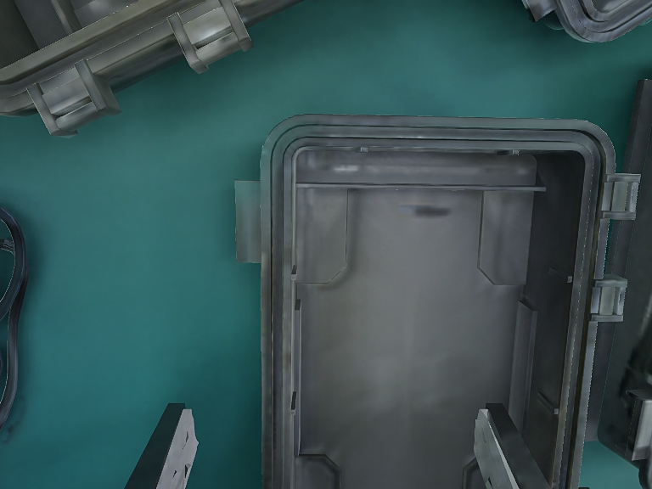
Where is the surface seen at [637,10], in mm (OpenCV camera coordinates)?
(99, -74, 159)

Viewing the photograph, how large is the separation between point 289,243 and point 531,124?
0.246ft

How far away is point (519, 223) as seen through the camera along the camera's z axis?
17.5cm

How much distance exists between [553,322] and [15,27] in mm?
169

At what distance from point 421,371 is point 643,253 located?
10.1 cm

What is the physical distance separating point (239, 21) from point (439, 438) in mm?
159

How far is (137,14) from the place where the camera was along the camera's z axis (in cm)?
9.8

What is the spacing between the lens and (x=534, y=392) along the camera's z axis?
0.17 meters

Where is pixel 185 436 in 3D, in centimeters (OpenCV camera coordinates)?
(-3.6, 4.9, 12.9)

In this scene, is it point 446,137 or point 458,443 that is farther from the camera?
point 458,443

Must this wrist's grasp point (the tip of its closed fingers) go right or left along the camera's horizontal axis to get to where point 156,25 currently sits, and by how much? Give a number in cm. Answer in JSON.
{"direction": "left", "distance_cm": 3.6}

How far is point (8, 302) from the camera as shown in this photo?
0.496 feet

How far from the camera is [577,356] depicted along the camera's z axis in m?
0.15

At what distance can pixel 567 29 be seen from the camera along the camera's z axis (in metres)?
0.16

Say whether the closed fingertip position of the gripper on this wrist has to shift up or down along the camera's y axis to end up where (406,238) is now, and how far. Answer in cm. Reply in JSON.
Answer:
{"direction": "up", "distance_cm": 5.2}

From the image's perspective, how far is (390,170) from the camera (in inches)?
6.67

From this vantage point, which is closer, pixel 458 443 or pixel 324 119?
pixel 324 119

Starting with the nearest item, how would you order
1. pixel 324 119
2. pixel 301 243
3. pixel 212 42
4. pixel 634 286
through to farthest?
pixel 212 42 → pixel 324 119 → pixel 301 243 → pixel 634 286

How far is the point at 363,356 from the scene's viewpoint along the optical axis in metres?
0.18

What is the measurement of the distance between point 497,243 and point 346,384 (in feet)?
0.24

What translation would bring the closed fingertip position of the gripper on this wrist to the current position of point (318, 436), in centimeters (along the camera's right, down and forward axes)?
(-0.5, 2.1, 4.9)

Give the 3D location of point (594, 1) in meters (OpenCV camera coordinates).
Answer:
(0.095, -0.086, 0.178)

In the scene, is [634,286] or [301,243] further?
[634,286]

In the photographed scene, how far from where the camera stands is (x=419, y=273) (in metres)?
0.18

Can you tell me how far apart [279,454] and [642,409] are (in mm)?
132

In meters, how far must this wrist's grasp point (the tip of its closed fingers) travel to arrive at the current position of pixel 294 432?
0.04

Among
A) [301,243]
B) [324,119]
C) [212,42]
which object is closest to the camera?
[212,42]
